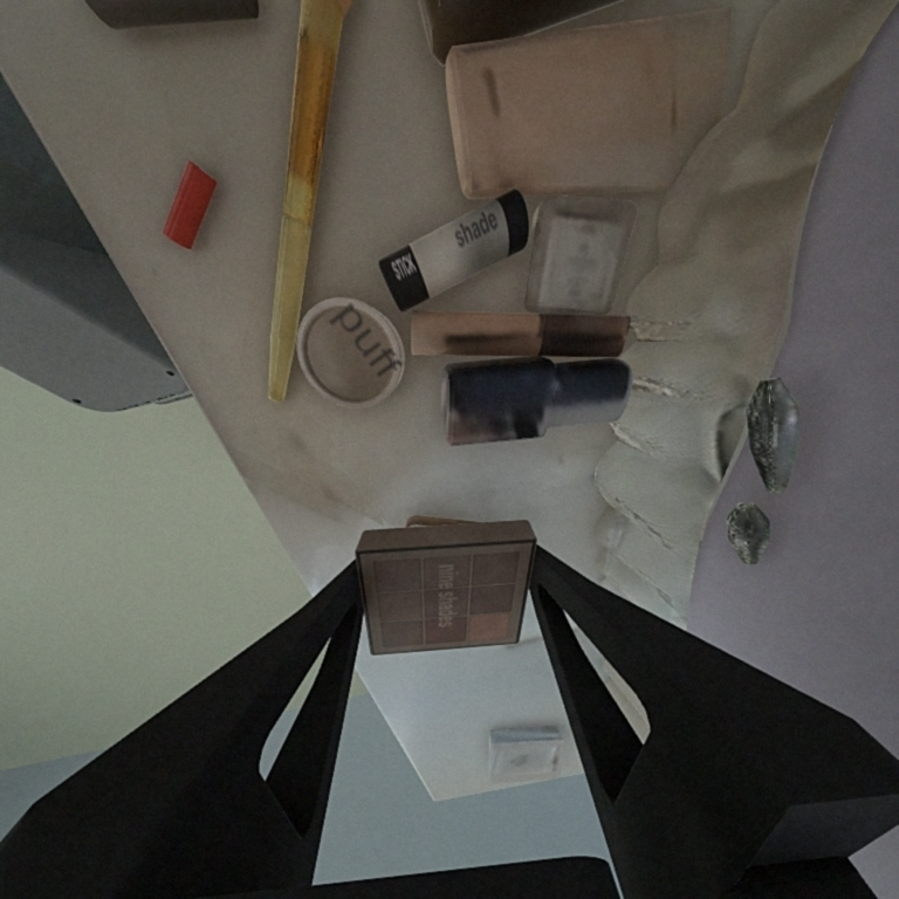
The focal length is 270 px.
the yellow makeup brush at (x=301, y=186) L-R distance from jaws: 5 cm left
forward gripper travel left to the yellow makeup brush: 6 cm
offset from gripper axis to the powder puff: 4 cm left / 8 cm up
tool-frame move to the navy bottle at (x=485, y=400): 2 cm right / 6 cm up / 4 cm forward
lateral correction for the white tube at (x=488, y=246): 2 cm right
